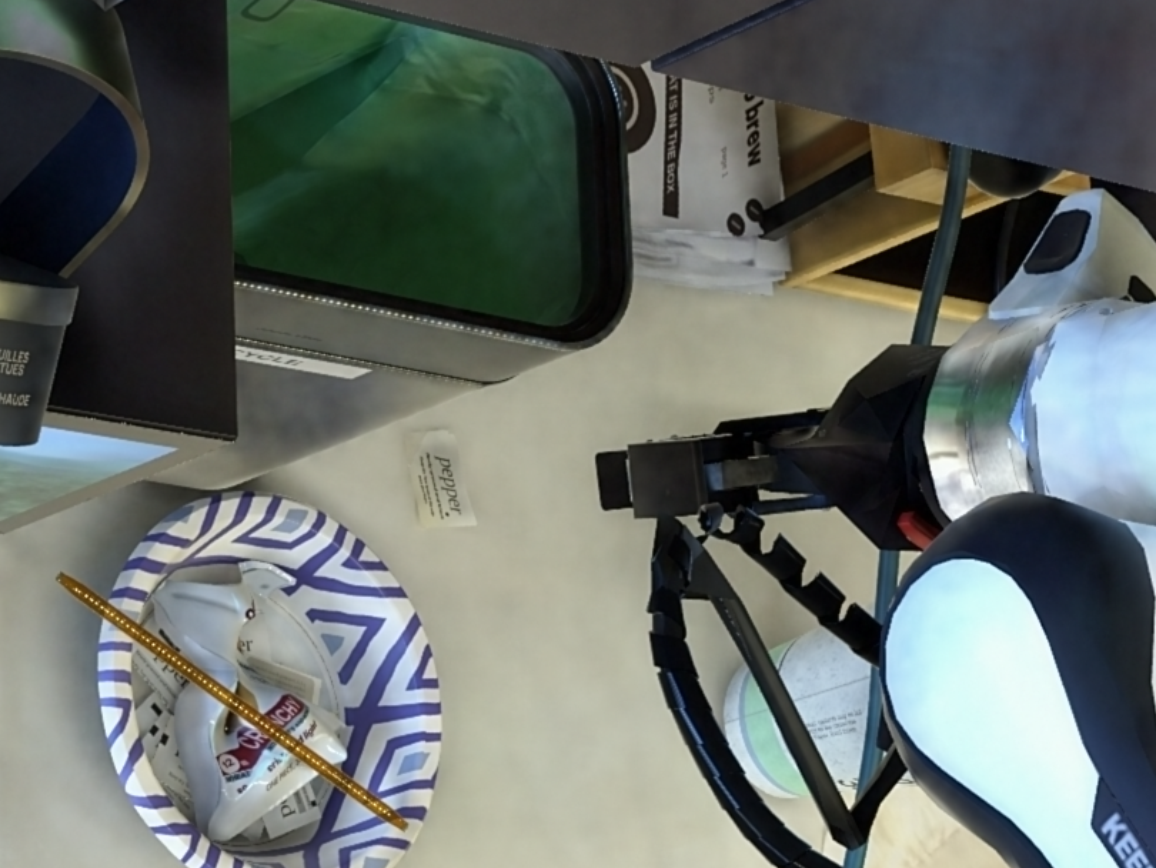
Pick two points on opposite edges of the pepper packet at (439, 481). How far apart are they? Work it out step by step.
Physical span ≈ 3.8 cm
Endpoints: (429, 431), (449, 526)
Span in pixels = √((449 - 429)² + (526 - 431)²) = 97 px
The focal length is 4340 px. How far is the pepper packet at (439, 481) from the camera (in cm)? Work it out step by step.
Depth = focal length · physical span / span in pixels = 4340 · 3.8 / 97 = 170.0 cm
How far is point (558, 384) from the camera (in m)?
1.743
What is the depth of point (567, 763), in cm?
170.2
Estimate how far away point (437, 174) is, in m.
1.558
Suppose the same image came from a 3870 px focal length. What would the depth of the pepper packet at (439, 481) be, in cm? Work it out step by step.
Depth = focal length · physical span / span in pixels = 3870 · 3.8 / 97 = 151.6 cm
